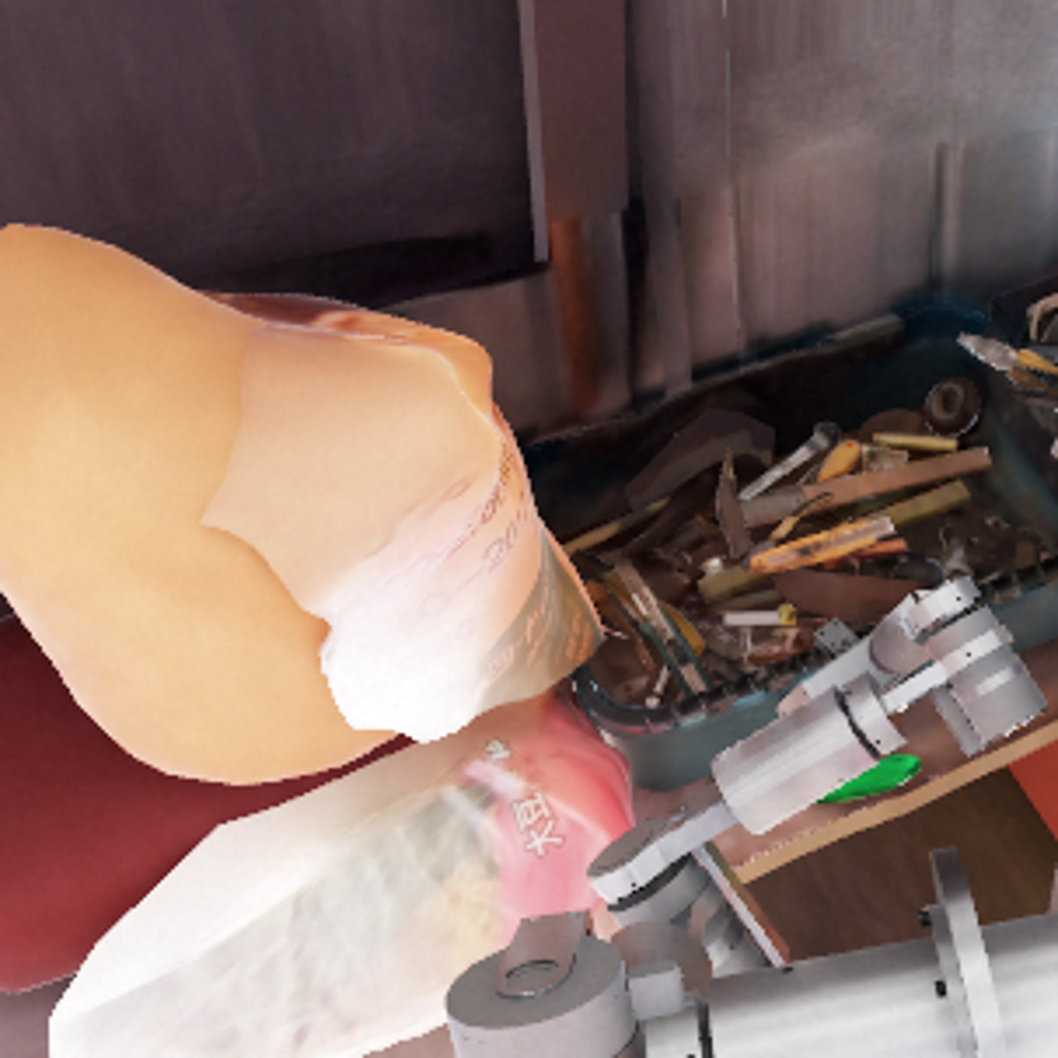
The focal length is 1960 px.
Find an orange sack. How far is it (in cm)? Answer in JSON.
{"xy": [103, 410], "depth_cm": 138.5}
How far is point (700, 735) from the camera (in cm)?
187.3
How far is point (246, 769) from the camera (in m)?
1.677
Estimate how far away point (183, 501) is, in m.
1.430
